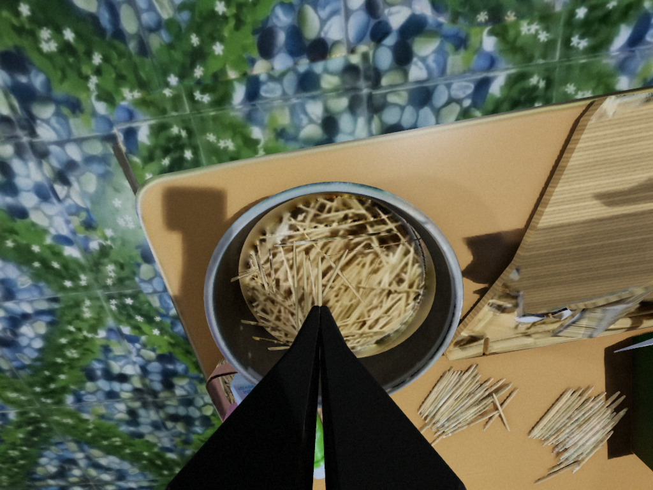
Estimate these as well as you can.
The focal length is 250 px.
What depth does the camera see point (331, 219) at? 118 mm.
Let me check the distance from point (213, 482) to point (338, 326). 113 mm.
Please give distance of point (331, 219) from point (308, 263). 27 mm.
